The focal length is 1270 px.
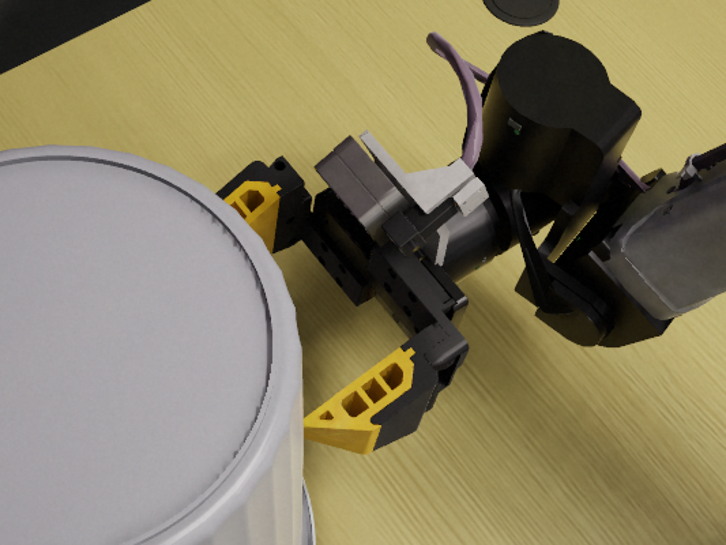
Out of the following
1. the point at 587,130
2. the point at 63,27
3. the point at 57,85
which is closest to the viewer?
the point at 587,130

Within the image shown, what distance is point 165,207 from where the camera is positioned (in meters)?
0.53

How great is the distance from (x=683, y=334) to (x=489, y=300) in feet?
0.42

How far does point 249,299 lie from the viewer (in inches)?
20.34

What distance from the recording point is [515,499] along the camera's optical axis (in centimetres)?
76.3

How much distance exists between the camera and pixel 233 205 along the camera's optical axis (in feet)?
2.14

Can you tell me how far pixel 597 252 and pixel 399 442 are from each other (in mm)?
202

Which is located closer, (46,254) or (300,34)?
(46,254)

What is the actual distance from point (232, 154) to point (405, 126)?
123 mm

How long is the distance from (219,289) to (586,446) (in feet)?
1.14

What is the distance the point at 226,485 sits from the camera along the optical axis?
18.78 inches

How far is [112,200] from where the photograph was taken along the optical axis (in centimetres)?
53.3

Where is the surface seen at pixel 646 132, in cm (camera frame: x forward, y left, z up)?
(91.0, -20.3, 10.0)

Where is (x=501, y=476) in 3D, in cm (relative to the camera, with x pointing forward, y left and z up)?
(76.9, -8.4, -12.3)

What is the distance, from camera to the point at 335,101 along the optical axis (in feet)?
2.94

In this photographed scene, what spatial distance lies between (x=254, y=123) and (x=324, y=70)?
0.07 m

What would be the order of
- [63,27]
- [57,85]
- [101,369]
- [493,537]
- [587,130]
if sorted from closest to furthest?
[101,369], [587,130], [493,537], [57,85], [63,27]

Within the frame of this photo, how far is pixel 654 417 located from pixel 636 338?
0.508 feet

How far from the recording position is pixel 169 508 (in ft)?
1.54

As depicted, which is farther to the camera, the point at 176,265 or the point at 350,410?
the point at 350,410

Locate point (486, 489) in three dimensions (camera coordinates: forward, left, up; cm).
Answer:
(76.4, -7.4, -13.1)

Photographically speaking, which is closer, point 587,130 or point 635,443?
point 587,130

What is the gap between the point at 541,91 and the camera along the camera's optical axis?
2.007 ft
